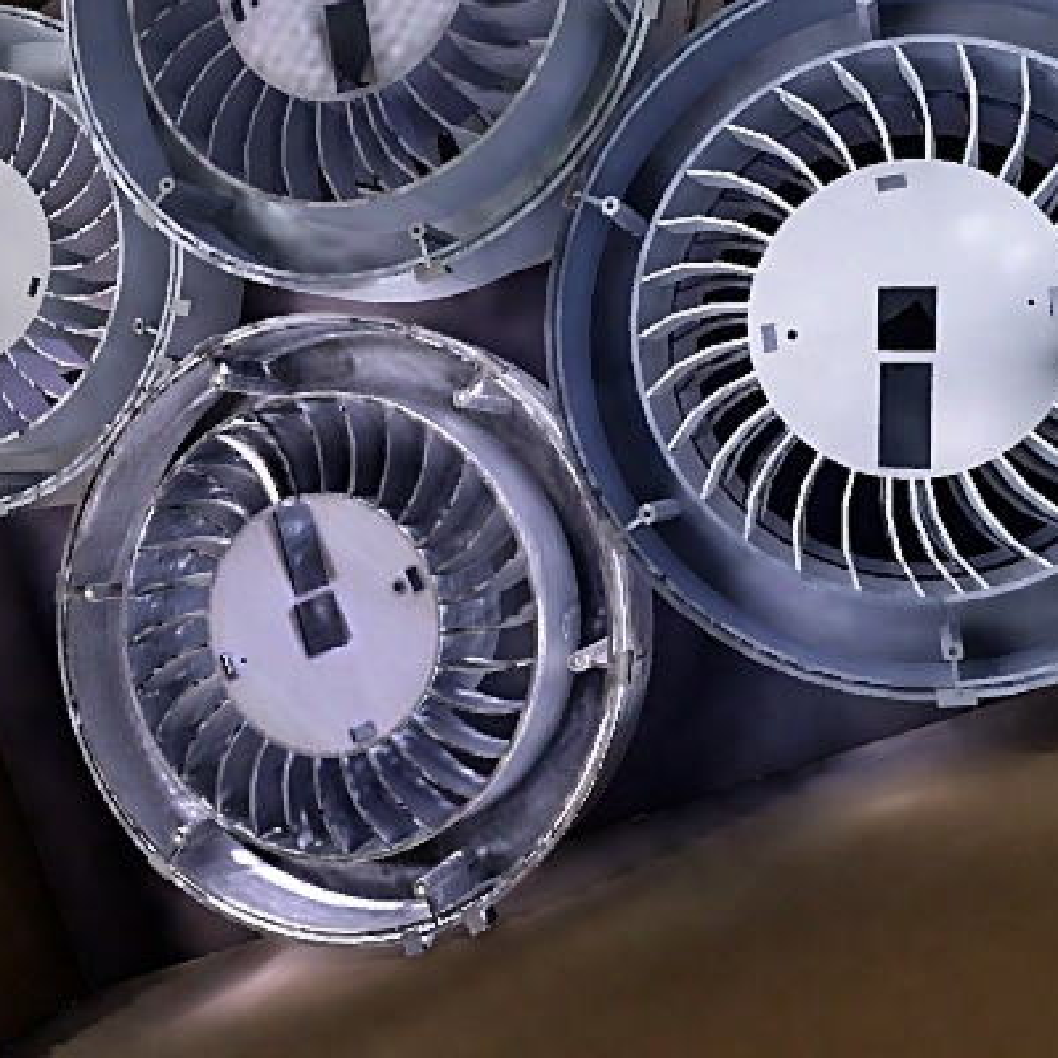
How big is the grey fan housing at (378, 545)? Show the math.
Real size ≈ 16.3 cm
Endpoints: (252, 927), (448, 337)
Apparent size = √((448 − 252)² + (927 − 337)²) = 622 px
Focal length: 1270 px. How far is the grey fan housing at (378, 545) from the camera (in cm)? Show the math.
Depth = focal length × real size / apparent size = 1270 × 16.3 / 622 = 33.3 cm
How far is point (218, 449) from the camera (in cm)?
34.8
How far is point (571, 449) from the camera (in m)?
0.289
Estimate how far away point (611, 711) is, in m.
0.298
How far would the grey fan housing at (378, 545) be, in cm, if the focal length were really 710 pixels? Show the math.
Depth = focal length × real size / apparent size = 710 × 16.3 / 622 = 18.6 cm
